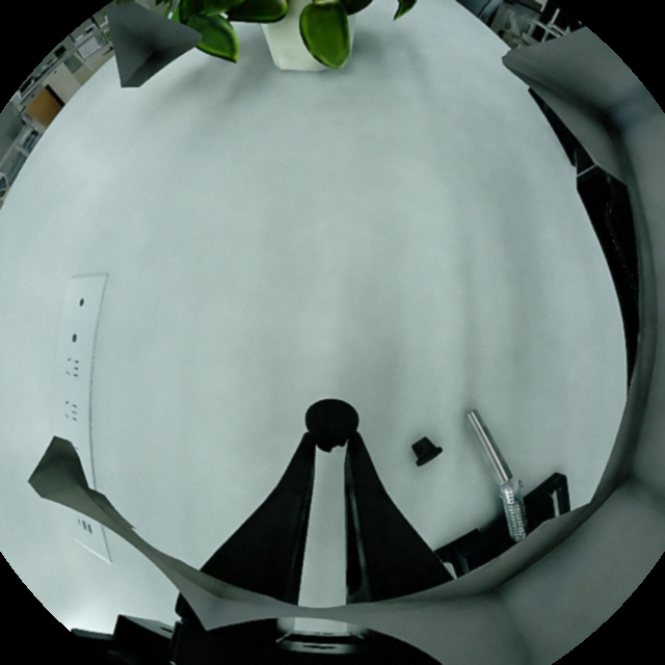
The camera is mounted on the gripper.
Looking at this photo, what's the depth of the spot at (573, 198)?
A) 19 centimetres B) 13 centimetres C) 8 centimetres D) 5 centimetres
A) 19 centimetres
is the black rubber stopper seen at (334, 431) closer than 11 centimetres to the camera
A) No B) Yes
B) Yes
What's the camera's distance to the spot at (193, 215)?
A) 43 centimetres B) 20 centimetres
B) 20 centimetres
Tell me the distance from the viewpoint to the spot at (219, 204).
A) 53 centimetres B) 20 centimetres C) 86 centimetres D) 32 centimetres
B) 20 centimetres
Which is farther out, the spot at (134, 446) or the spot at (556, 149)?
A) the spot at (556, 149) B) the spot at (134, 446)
A) the spot at (556, 149)
